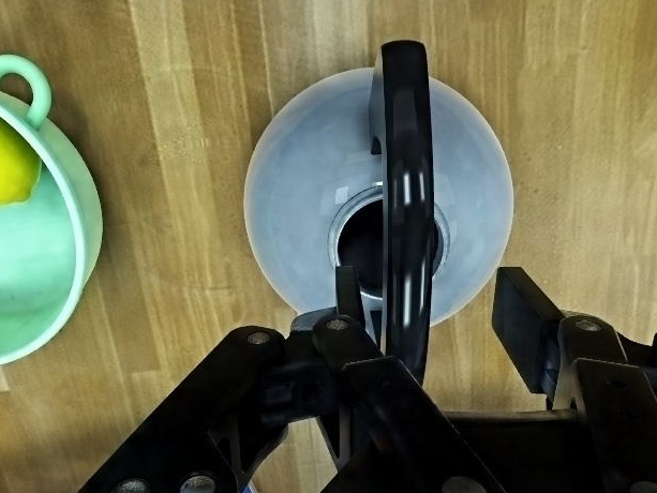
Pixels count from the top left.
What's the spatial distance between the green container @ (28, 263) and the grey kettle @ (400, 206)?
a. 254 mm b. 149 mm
a
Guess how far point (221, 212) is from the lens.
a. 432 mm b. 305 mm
b
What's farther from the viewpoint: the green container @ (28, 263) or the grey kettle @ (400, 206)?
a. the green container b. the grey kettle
a
